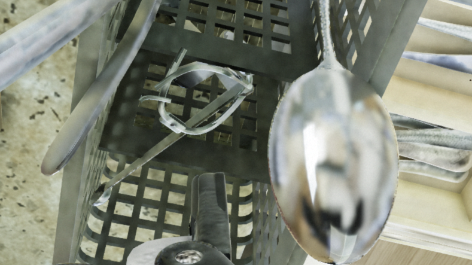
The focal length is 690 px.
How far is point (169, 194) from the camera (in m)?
0.449
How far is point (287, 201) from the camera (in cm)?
20.1
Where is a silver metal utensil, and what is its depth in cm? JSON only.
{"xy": [196, 74], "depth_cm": 29.1}
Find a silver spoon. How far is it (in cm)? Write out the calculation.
Position in the image: (354, 131)
Edges: (273, 116), (390, 116)
Apparent size = 390 - 273 = 117 px
True size ≈ 3.6 cm
Distance = focal length × true size / apparent size = 690 × 3.6 / 117 = 21.2 cm
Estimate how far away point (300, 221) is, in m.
0.199
